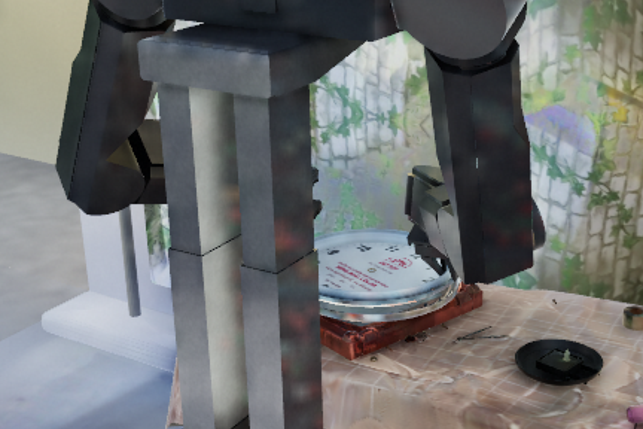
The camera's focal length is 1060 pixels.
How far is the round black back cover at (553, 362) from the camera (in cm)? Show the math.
Actual size ~ 12.6 cm
Edge pixels: (516, 362), (602, 362)
Size in the image = 602 - 516 = 86 px
Distance = focal length * actual size / size in the image = 1060 * 12.6 / 86 = 155.3 cm
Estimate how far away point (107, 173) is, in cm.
140.3
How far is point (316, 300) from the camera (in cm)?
113.6
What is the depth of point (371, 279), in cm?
171.8
